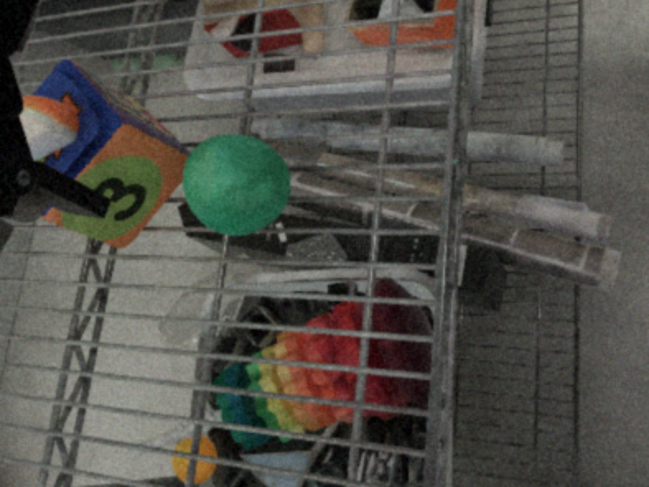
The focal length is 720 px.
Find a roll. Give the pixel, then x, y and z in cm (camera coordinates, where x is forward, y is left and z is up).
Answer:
[519,153], at (95.2, -26.2, 12.1)

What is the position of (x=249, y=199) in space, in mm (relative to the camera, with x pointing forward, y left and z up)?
(410, 43, 25)

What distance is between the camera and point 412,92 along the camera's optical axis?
984 millimetres

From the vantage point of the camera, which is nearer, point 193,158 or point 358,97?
point 193,158

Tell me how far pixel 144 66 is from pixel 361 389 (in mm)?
314

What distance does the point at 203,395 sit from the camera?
453 millimetres

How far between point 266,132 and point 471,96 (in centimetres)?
32.9

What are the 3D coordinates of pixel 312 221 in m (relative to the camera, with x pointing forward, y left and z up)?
(0.982, 0.017, 0.031)

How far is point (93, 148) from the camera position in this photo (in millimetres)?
425

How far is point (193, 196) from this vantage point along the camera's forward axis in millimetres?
422

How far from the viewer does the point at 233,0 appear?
94.4 cm

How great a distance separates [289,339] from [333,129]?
1.212 feet

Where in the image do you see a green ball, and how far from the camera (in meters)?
(242,186), 0.406 meters

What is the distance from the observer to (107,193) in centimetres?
44.9

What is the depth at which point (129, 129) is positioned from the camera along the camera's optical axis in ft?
1.396

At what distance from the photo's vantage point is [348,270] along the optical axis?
929mm

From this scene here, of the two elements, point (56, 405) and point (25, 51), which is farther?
point (25, 51)

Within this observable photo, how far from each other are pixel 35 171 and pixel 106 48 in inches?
54.42

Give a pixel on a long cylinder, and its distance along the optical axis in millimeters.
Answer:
[519,203], 941 millimeters

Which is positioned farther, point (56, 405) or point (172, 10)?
point (172, 10)
